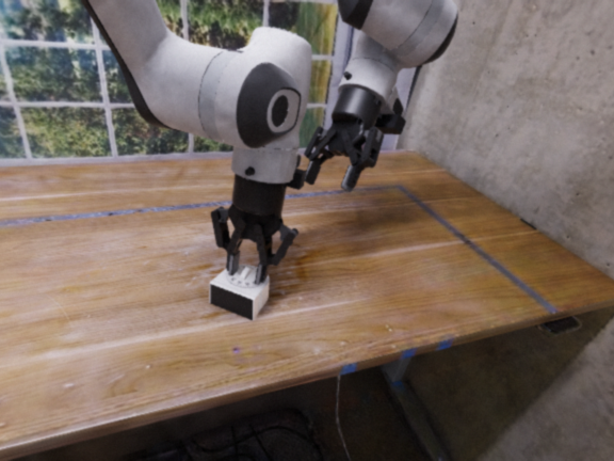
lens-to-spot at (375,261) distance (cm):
72.9
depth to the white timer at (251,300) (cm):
53.8
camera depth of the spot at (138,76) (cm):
36.5
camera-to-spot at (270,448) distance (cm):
120.5
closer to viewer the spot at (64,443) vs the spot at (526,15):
spot at (64,443)
